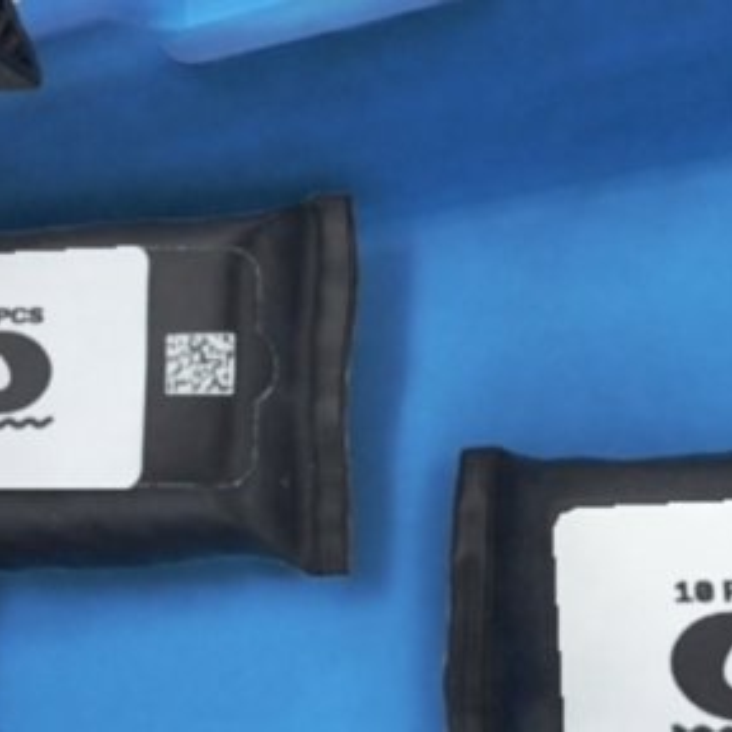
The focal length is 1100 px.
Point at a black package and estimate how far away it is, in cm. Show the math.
Position in the image: (128, 362)
Edges: (95, 571), (97, 221)
Span in the image = √((97 - 95)² + (571 - 221)²) = 350 px
Physical span ≈ 7.8 cm
Distance from the camera = focal length · physical span / span in the image = 1100 · 7.8 / 350 = 24.5 cm
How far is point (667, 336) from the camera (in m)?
0.239
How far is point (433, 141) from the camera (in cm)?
24.1
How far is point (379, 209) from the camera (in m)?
0.263
